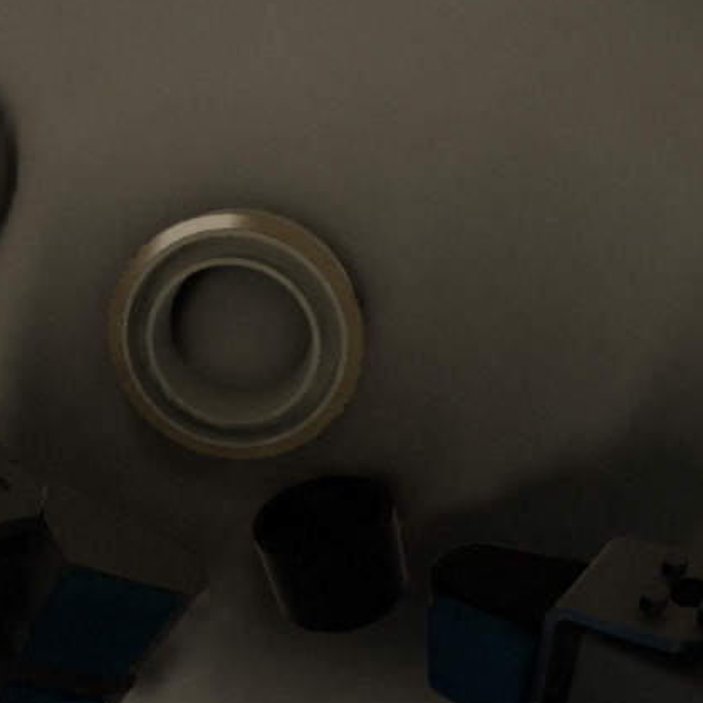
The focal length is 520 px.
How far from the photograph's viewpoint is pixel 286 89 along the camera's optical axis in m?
0.077

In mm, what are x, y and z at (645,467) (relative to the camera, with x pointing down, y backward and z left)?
(29, -107, -68)

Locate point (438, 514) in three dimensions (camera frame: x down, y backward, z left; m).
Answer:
(0.034, -0.105, -0.018)

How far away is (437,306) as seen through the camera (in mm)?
90

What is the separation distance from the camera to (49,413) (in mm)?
92

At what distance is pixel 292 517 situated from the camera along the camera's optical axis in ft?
0.310

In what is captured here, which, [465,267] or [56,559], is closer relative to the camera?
[56,559]

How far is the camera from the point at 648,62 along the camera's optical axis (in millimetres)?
78

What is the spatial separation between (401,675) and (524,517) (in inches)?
2.30

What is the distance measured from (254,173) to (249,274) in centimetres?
1.7

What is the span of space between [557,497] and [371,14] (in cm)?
10.3

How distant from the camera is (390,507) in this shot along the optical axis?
0.282ft

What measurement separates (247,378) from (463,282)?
4.2cm

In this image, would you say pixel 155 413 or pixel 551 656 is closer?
pixel 551 656

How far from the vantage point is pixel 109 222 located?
0.266 feet

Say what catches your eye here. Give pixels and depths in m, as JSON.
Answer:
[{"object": "black tape spindle", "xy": [333, 586], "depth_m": 0.078}, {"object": "tape roll", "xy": [131, 353], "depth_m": 0.079}]

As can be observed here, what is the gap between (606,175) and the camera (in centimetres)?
8.5
